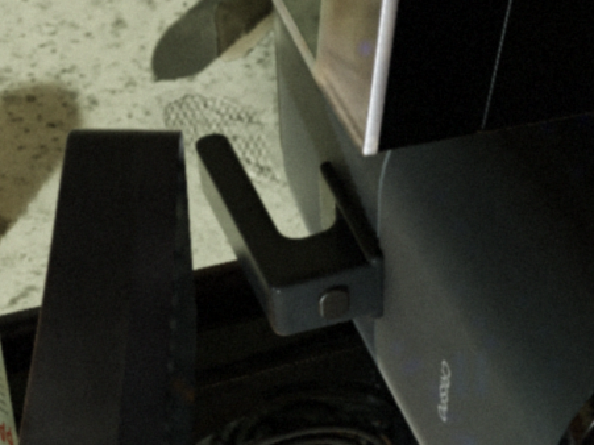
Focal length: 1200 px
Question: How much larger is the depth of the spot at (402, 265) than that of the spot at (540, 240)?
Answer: 3.3in

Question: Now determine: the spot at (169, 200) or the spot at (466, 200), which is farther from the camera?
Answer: the spot at (466, 200)

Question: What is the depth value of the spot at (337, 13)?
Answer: 10.0in

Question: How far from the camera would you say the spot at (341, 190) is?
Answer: 20.6in

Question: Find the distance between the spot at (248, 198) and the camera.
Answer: 20.8in

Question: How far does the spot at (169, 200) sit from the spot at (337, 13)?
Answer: 7.5in

